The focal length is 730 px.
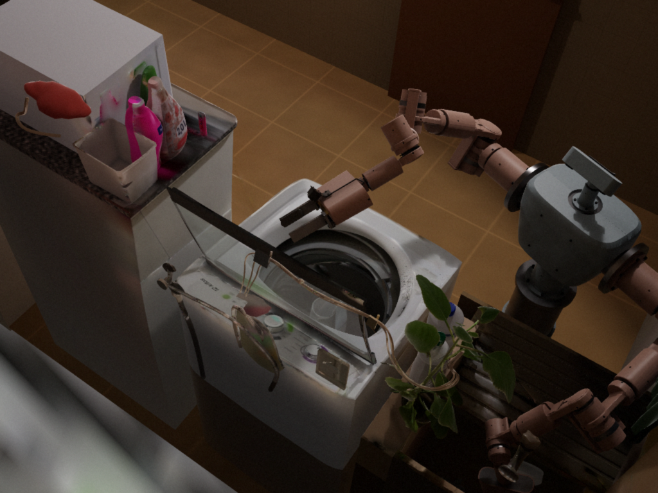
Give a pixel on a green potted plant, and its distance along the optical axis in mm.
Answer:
(504, 377), 1564 mm

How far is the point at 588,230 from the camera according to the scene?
1860 millimetres

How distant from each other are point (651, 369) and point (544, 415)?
0.284m

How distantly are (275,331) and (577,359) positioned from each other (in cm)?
84.2

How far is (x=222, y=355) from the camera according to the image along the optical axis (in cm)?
215.0

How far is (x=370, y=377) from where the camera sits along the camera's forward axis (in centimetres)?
190.2

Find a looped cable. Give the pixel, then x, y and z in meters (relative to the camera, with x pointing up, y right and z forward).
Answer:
(255, 309), at (-0.149, -0.175, 1.728)

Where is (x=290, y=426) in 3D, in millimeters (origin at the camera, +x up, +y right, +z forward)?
(-544, -117, 2191)

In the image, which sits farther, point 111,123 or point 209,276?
point 209,276

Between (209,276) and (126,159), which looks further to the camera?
(209,276)

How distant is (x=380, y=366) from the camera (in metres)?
1.929

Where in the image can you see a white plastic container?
[105, 149]

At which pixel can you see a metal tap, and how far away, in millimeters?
(508, 471), 1525 millimeters

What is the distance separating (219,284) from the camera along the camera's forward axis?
210.0 cm

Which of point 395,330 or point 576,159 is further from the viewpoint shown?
point 395,330

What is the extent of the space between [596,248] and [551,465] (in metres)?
0.609

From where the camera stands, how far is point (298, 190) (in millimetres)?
2428

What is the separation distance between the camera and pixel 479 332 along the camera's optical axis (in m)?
2.105

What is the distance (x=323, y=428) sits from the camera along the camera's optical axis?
6.734 feet

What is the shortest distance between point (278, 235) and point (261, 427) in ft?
2.033

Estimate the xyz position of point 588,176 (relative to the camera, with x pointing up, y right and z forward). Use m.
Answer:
(0.171, 0.638, 1.780)
